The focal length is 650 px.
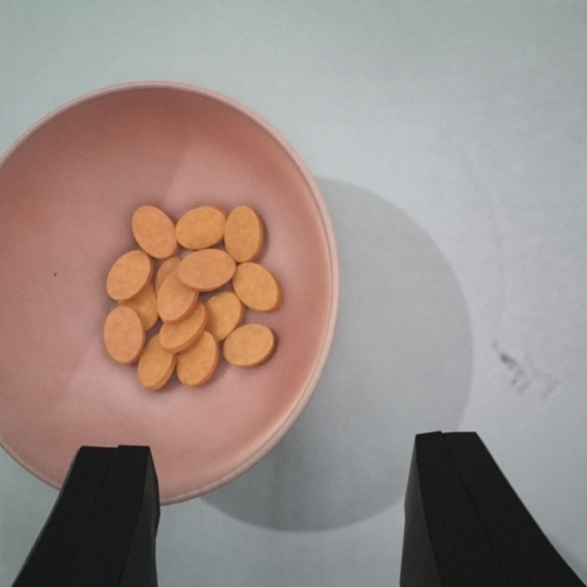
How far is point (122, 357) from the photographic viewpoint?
246 millimetres

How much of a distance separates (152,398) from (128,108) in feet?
0.346

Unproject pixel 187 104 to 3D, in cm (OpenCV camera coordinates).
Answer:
(-3.4, -6.1, 20.7)

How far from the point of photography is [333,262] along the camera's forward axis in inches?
7.16

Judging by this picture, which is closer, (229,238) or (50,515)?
(50,515)

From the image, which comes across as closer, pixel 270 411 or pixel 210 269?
pixel 270 411

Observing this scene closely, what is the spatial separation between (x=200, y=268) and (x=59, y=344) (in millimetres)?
61

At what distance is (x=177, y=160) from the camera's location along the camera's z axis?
23.8 centimetres

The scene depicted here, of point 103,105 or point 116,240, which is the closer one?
point 103,105

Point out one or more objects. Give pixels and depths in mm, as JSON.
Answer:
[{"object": "orange oval disc", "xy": [192, 270], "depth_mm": 239}]

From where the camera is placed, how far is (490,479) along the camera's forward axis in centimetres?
10.5

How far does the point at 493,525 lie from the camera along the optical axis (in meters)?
0.096

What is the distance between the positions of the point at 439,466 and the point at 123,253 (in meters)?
0.179

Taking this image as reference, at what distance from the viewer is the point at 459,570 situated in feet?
0.291

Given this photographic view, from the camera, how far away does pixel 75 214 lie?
244 millimetres

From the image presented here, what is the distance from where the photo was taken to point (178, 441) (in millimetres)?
228

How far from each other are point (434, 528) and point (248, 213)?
0.159m

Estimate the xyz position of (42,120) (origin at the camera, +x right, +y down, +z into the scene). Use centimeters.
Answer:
(-8.2, -5.7, 21.0)
